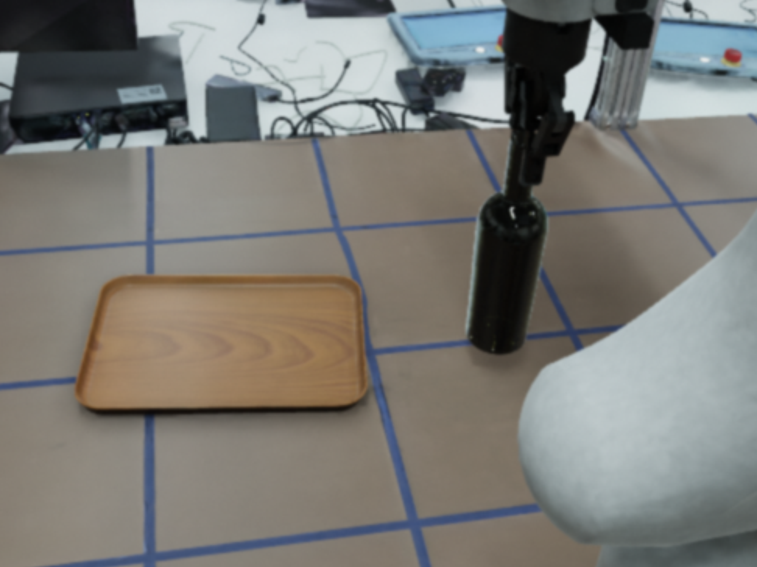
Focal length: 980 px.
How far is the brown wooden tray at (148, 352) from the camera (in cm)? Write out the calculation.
Real span ~ 30.7 cm
Edges: (86, 344), (364, 344)
Span in pixels = 364 - 86 = 278 px
Depth = focal length * real span / span in pixels = 980 * 30.7 / 278 = 108.2 cm
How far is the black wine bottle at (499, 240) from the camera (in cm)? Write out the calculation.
Real span ~ 6.9 cm
Edges: (475, 236), (543, 249)
Span in pixels = sqrt((543 - 475)**2 + (249 - 236)**2) = 69 px
Depth = focal length * real span / span in pixels = 980 * 6.9 / 69 = 98.0 cm
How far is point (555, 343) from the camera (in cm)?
113.6
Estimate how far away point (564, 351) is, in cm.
112.6
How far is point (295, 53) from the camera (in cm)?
189.3
